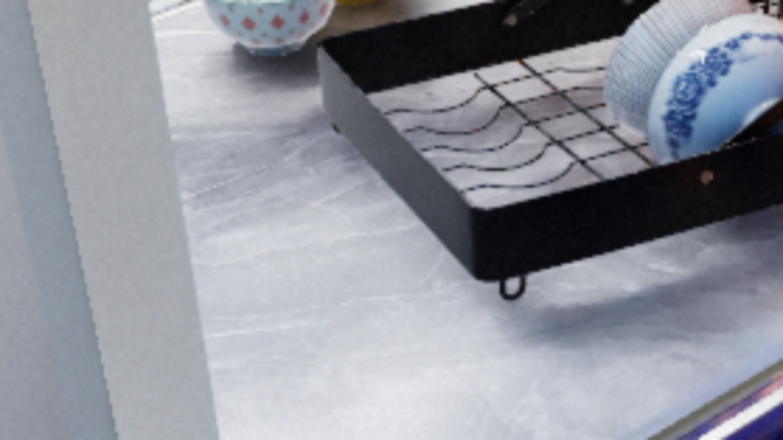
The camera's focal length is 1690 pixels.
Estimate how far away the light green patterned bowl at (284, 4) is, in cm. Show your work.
True size ≈ 10.4 cm
Edge pixels: (202, 4), (333, 4)
Size in the image = 333 − 202 = 131 px
Distance from the camera = focal length × true size / size in the image = 1690 × 10.4 / 131 = 134.2 cm
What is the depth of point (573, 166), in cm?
118.0
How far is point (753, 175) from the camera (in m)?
1.050
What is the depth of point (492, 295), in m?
1.054
